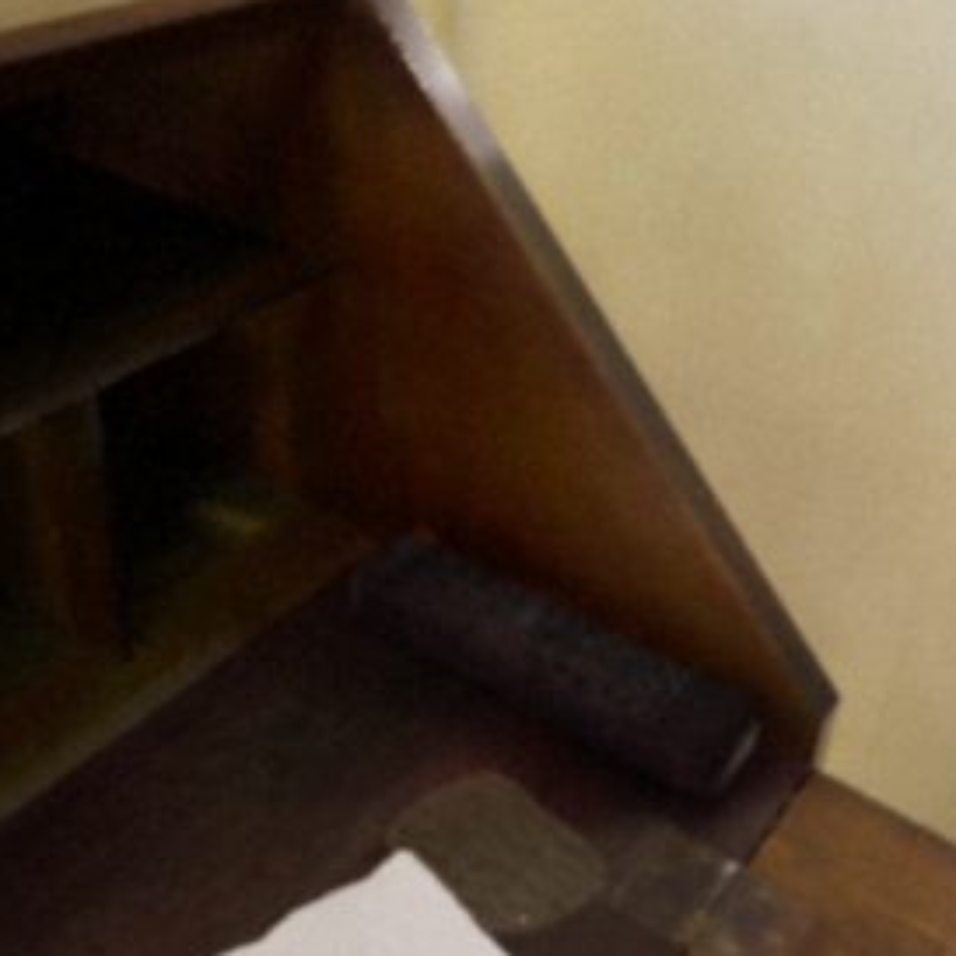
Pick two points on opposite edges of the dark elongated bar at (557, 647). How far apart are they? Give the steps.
Real size ≈ 4.5 cm
Edge pixels: (528, 706), (575, 612)
Size in the image = √((575 - 528)² + (706 - 612)²) = 105 px
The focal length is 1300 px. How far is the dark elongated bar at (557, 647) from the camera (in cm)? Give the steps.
Depth = focal length · real size / size in the image = 1300 · 4.5 / 105 = 55.7 cm
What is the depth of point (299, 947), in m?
0.416
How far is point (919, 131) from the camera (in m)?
0.835
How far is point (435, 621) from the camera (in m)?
0.525
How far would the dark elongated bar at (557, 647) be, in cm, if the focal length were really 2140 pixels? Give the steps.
Depth = focal length · real size / size in the image = 2140 · 4.5 / 105 = 91.7 cm
